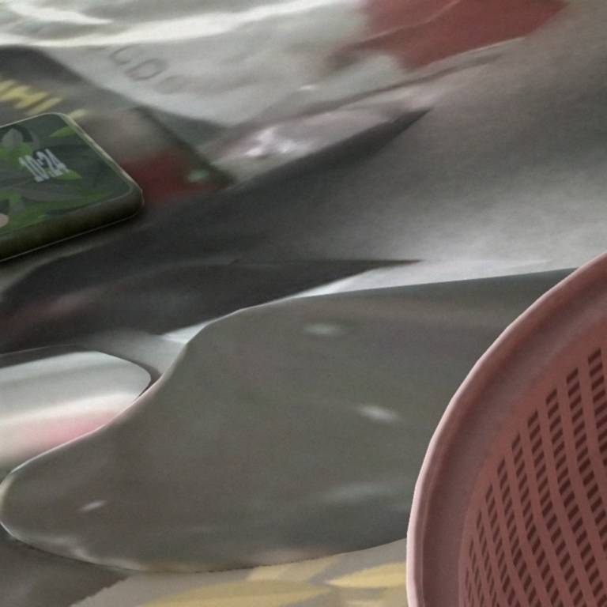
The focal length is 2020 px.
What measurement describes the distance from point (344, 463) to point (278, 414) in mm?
21

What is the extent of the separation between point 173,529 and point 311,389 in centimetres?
5.0

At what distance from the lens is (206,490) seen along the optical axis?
1.664 feet

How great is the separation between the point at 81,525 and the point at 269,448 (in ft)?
0.167

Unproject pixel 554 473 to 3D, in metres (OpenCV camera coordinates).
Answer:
(0.051, 0.035, 0.411)

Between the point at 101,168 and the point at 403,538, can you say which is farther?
the point at 101,168

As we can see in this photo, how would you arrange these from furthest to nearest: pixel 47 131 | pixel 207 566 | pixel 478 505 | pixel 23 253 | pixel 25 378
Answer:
pixel 47 131
pixel 23 253
pixel 25 378
pixel 207 566
pixel 478 505

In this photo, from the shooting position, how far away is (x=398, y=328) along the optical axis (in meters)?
0.516

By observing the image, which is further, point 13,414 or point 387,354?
point 13,414

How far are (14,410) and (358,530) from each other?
0.109m

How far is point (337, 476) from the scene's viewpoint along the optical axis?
0.506 m

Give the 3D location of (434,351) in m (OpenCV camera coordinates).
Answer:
(0.033, 0.012, 0.514)

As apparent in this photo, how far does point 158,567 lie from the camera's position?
493 millimetres

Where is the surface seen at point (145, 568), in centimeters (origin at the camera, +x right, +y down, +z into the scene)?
(-3.9, 6.5, 49.4)

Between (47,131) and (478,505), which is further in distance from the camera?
(47,131)

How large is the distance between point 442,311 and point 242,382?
5.5cm

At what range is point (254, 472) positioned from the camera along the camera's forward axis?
0.508m

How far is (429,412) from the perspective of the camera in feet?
1.674

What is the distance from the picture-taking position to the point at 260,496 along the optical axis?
50.4 centimetres

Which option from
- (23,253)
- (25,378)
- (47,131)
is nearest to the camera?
(25,378)

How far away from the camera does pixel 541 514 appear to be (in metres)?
0.408

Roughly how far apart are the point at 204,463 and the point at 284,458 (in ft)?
0.068

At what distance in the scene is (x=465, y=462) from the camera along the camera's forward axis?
375mm
